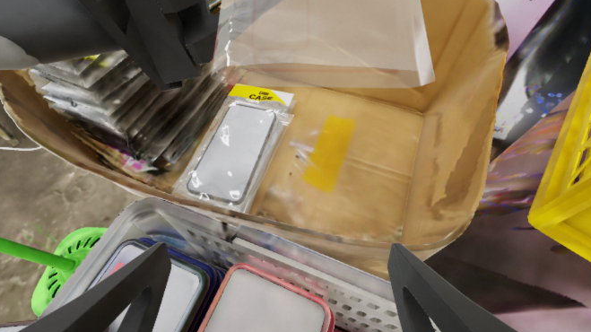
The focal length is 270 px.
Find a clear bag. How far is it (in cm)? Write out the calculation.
Position in the image: (364, 24)
Edge pixels: (220, 6), (421, 6)
Size in pixels = 421 - 220 = 201 px
Physical size ≈ 9.4 cm
Depth = focal length * physical size / size in pixels = 270 * 9.4 / 201 = 12.6 cm
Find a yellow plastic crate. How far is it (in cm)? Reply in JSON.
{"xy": [584, 204], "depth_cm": 11.7}
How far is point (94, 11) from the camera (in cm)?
10.9
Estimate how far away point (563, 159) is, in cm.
15.6
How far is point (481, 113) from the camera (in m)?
0.276
